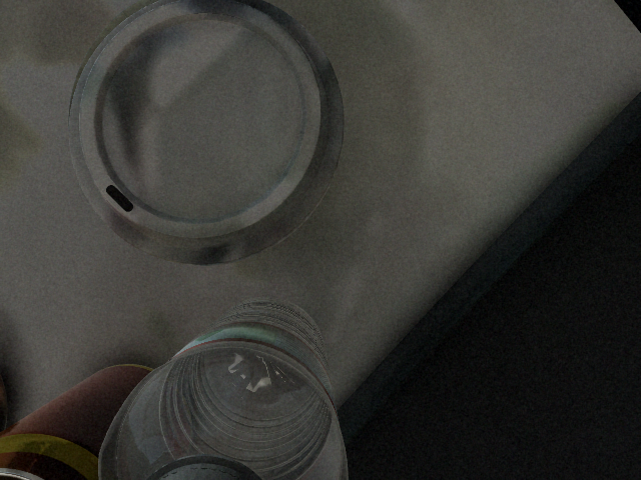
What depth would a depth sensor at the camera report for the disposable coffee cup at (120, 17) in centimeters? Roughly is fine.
17
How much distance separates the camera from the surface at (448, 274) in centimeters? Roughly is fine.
29
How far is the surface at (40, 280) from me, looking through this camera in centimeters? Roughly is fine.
28
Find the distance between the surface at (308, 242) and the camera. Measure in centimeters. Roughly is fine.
28
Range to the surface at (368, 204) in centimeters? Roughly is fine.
29
